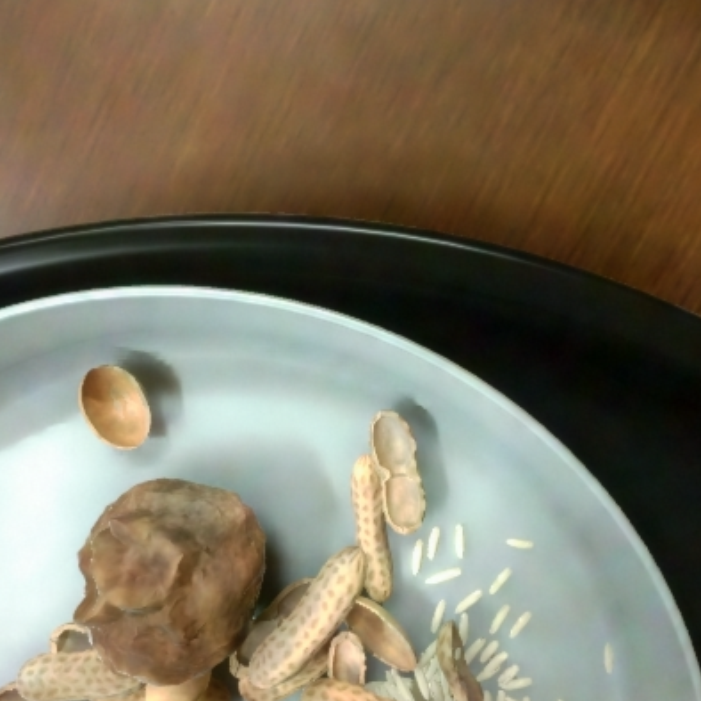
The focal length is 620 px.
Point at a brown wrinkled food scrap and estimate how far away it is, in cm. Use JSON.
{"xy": [180, 575], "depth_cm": 10.3}
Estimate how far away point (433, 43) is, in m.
0.120
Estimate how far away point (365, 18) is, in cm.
11.9
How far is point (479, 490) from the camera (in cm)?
12.2
